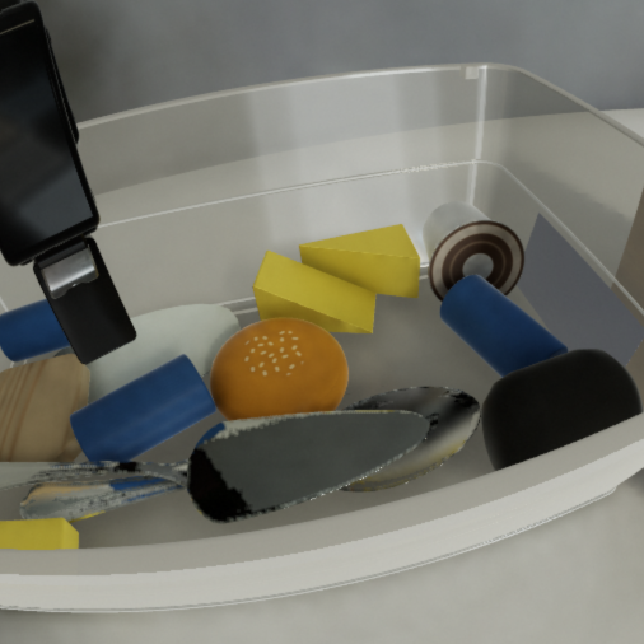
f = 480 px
1. How far off is the toy bun @ column 280, row 383 from whoever took this picture? Round it.
It's about 19 cm away.
2. the depth at the cake server @ column 293, row 466? Round it.
Roughly 17 cm.
3. What's the extra depth of the surface at column 26, row 351 beyond the surface at column 43, row 110? Round it.
14 cm farther.
